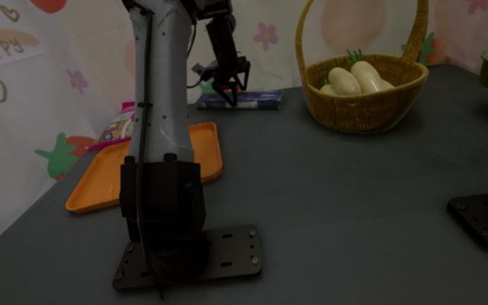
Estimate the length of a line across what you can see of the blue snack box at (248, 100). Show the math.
True size ≈ 26.5 cm
Opposite edges: (196, 100), (283, 100)
Size in the image = 283 − 196 = 87 px
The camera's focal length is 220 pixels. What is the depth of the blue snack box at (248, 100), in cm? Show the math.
Distance from the camera = focal length × true size ÷ size in the image = 220 × 26.5 ÷ 87 = 67.0 cm
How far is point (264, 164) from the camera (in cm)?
44.8
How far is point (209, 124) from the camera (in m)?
0.59
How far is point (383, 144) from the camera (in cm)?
43.2
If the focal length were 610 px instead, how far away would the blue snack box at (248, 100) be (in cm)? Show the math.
Distance from the camera = focal length × true size ÷ size in the image = 610 × 26.5 ÷ 87 = 185.8 cm
